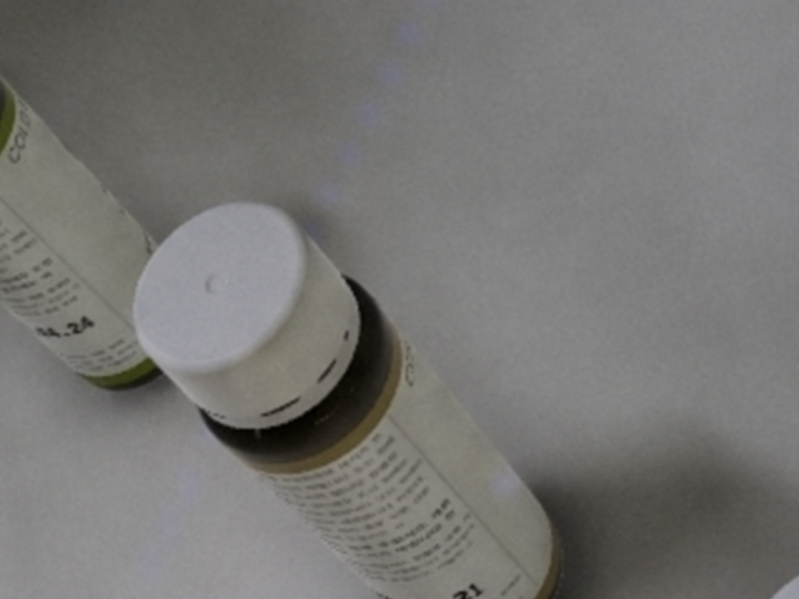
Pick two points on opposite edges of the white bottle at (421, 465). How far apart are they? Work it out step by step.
Physical size ≈ 2.3 cm
Opposite edges: (328, 548), (473, 419)
Apparent size = √((473 - 328)² + (548 - 419)²) = 194 px
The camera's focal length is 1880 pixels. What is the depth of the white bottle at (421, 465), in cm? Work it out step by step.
Distance from the camera = focal length × physical size / apparent size = 1880 × 2.3 / 194 = 22.3 cm
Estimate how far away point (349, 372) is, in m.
0.20
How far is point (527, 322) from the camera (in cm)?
27.4
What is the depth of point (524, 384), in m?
0.27
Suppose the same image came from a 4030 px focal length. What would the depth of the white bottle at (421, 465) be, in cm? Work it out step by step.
Distance from the camera = focal length × physical size / apparent size = 4030 × 2.3 / 194 = 47.8 cm
